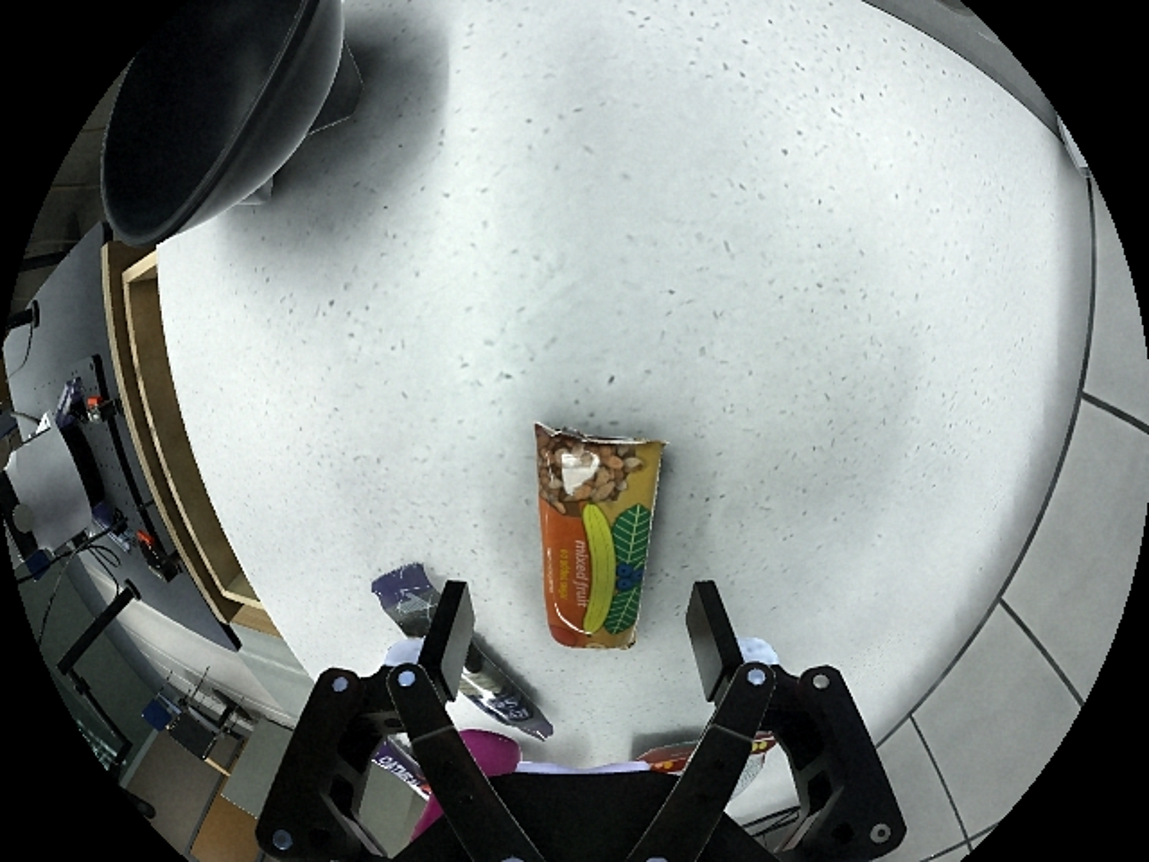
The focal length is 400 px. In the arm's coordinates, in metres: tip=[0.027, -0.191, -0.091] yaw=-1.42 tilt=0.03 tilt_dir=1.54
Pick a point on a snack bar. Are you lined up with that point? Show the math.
Snack bar: pixel (530, 719)
Spot straight below the gripper: (580, 572)
Gap right in the image ≈ -0.030 m
Gap up in the image ≈ -0.140 m
Image right, in the arm's axes = (cos(yaw), sin(yaw)) = (cos(-1.42), sin(-1.42)) = (0.150, -0.989)
Image up, in the arm's axes = (-sin(yaw), cos(yaw)) = (0.989, 0.150)
Move = gap right * image right + gap up * image up = -0.030 * (0.150, -0.989) + (-0.140) * (0.989, 0.150) = (-0.143, 0.009) m
Goal = tip + move = (0.027, -0.191) + (-0.143, 0.009) = (-0.116, -0.182) m
Distance to move = sqrt((-0.143)^2 + 0.009^2) = 0.143 m
Lined up (within 0.02 m)? 0.143 >= 0.02, so no
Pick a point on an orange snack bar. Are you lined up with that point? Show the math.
Orange snack bar: pixel (613, 500)
Spot straight below the gripper: (580, 572)
Gap right in the image ≈ 0.010 m
Gap up in the image ≈ 0.034 m
Image right, in the arm's axes = (cos(yaw), sin(yaw)) = (cos(-1.42), sin(-1.42)) = (0.150, -0.989)
Image up, in the arm's axes = (-sin(yaw), cos(yaw)) = (0.989, 0.150)
Move = gap right * image right + gap up * image up = 0.010 * (0.150, -0.989) + 0.034 * (0.989, 0.150) = (0.035, -0.005) m
Goal = tip + move = (0.027, -0.191) + (0.035, -0.005) = (0.062, -0.196) m
Distance to move = sqrt(0.035^2 + (-0.005)^2) = 0.035 m
Lined up (within 0.02 m)? 0.035 >= 0.02, so no
